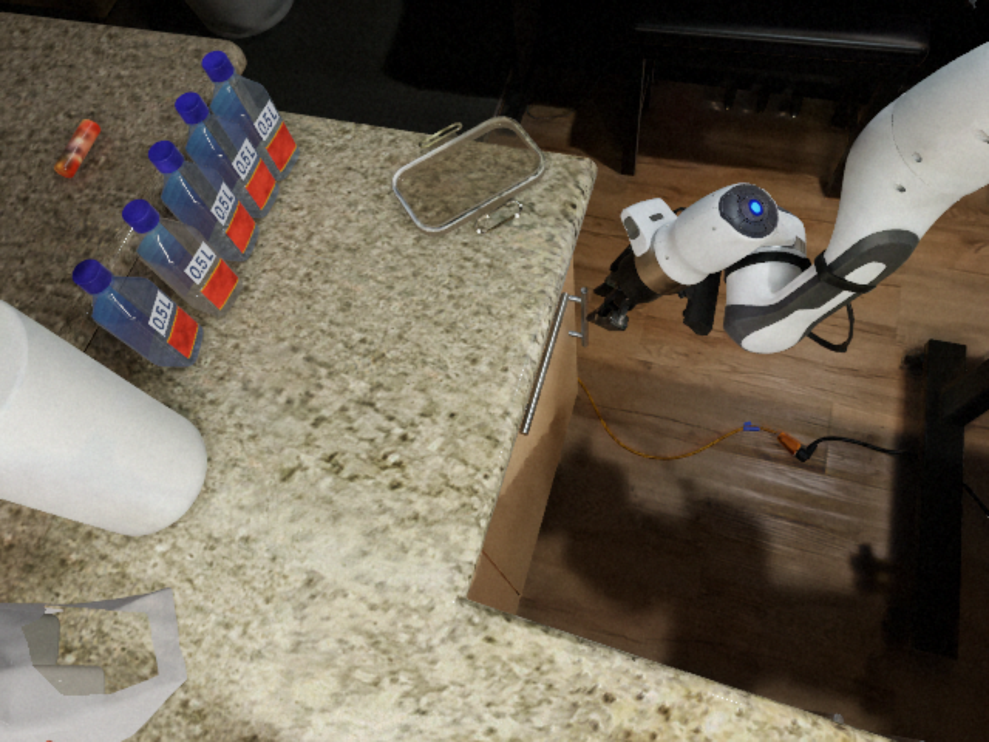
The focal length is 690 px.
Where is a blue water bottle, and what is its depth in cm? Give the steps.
Location: (119, 314)
Opposite edges: (128, 345), (165, 293)
Size in pixels = √((165 − 128)² + (345 − 293)²) = 64 px
Actual size ≈ 7.2 cm
Depth = focal length × actual size / size in pixels = 690 × 7.2 / 64 = 77.6 cm
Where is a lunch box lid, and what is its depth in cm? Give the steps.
Location: (507, 149)
Opposite edges: (407, 213), (534, 143)
Size in pixels = √((534 − 407)² + (213 − 143)²) = 145 px
Actual size ≈ 18.8 cm
Depth = focal length × actual size / size in pixels = 690 × 18.8 / 145 = 89.5 cm
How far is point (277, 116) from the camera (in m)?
0.88
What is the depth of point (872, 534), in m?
1.47
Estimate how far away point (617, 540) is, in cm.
152.8
